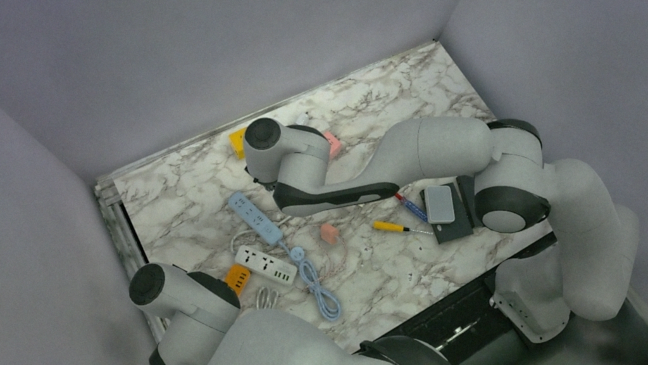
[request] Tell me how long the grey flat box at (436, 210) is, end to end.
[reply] roughly 0.4 feet
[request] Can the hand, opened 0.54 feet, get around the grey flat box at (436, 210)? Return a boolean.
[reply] true
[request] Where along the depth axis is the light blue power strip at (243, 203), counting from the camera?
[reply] roughly 4.0 feet
